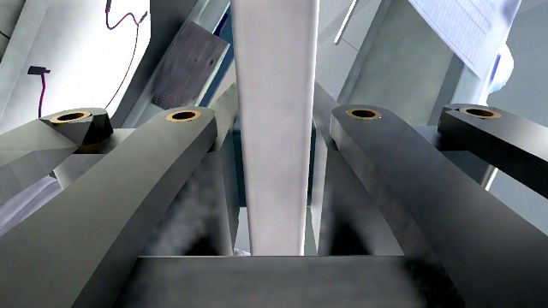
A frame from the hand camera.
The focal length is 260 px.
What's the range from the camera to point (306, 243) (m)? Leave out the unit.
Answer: 0.620
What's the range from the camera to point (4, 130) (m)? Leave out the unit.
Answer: 0.207
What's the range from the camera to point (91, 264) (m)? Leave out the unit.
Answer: 0.018
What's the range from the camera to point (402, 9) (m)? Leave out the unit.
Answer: 0.767
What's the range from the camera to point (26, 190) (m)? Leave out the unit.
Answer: 0.188
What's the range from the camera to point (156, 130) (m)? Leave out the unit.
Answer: 0.040
